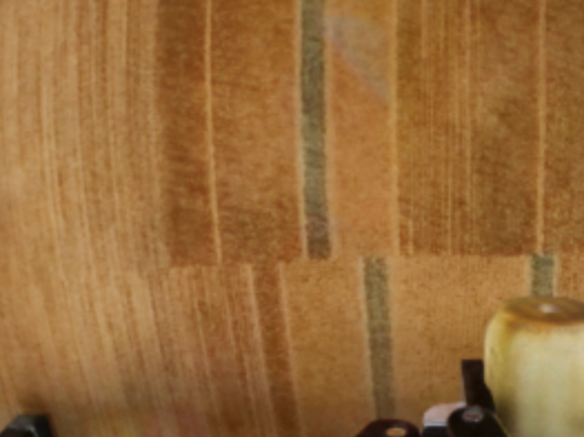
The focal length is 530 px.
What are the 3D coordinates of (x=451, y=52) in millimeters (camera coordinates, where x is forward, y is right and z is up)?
(877, 262, 304)

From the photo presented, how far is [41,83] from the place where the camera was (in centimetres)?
106.2

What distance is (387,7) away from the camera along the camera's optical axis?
0.89 meters

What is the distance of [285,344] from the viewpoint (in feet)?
3.34

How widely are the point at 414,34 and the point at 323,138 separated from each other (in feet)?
0.81

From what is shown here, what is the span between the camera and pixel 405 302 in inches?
37.53

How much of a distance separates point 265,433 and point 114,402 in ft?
1.22

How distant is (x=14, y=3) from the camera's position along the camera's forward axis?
1057mm

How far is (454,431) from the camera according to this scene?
0.11 metres

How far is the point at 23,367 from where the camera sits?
1.18 metres

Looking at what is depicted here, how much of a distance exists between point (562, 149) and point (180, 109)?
71.0 cm

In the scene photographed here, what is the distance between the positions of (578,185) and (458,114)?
10.05 inches

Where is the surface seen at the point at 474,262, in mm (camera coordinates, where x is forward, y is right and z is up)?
(915, 331, -77)

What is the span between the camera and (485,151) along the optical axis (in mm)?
886

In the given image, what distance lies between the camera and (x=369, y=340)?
97.8 centimetres

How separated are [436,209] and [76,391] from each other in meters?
0.91

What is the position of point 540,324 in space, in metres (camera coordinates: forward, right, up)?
(0.116, 0.061, -0.025)
